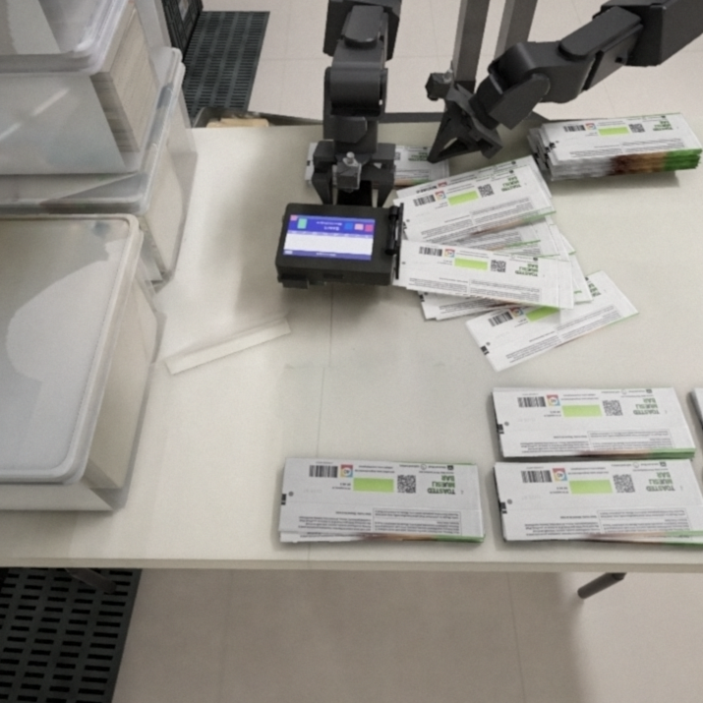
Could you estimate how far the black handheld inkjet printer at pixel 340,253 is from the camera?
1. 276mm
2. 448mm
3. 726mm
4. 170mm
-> 3. 726mm
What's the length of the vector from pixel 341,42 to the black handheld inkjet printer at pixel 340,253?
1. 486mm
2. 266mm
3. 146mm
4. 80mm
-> 2. 266mm
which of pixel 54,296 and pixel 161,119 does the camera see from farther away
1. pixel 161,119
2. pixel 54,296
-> 1. pixel 161,119
